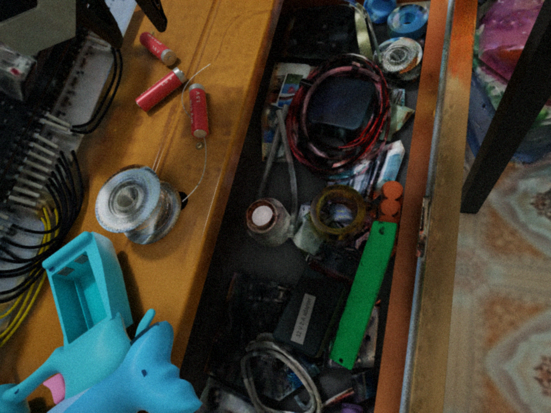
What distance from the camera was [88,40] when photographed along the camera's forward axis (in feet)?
1.115

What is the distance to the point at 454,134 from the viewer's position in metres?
0.285

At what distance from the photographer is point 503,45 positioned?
685 mm

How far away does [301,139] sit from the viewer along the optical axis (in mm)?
426

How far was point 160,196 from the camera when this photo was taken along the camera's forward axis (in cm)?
27.2

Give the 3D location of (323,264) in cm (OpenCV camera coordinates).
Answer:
(4.8, 5.8, 35.2)

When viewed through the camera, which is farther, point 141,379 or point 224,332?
point 224,332

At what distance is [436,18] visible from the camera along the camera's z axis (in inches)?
15.41

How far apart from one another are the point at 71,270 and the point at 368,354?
25.7 centimetres

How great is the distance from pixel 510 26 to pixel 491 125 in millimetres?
241

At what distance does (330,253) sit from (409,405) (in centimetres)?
15.6

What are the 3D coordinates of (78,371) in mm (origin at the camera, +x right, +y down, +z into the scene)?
(-117, 98, 211)

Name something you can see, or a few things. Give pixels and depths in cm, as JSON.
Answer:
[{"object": "green bar", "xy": [364, 289], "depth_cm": 31.8}, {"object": "blue toy dolphin", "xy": [82, 265], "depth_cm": 26.5}, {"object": "red battery", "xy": [195, 92], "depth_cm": 30.9}, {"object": "solder wire spool", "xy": [126, 192], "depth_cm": 27.2}, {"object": "blue tape", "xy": [419, 20], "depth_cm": 41.7}]

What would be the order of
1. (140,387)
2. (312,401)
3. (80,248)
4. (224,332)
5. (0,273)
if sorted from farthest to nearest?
(224,332), (312,401), (0,273), (80,248), (140,387)

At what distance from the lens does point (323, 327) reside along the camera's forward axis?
0.306m

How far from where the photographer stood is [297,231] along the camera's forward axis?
378mm

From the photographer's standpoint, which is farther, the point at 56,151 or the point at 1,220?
the point at 56,151

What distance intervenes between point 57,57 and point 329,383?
0.383m
